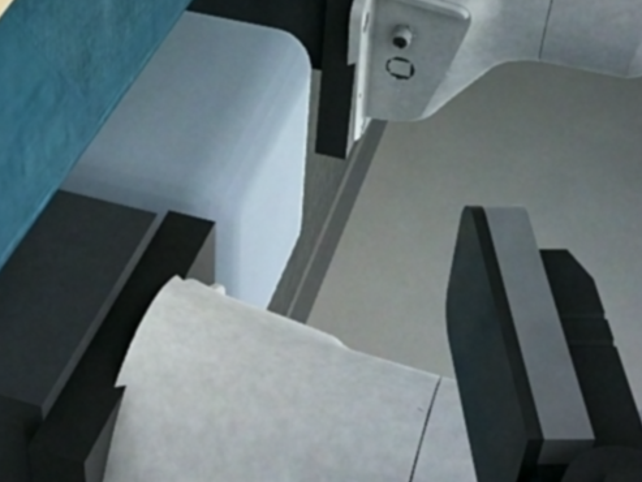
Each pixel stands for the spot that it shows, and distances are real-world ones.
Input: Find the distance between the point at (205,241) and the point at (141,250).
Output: The distance is about 1.4in.
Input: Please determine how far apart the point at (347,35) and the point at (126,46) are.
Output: roughly 17.5in
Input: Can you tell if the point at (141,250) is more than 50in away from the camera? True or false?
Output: False
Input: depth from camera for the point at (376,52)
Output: Estimated at 38.8in.
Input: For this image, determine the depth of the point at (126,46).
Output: Maybe 20.7in.
